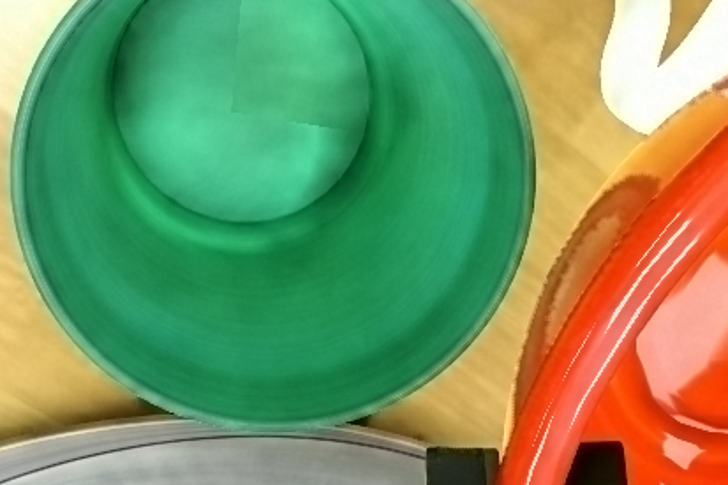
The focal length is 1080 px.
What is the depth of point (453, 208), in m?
0.189
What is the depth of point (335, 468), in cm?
26.2
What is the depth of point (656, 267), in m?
0.084
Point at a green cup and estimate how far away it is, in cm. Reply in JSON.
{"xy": [291, 263], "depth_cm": 21.9}
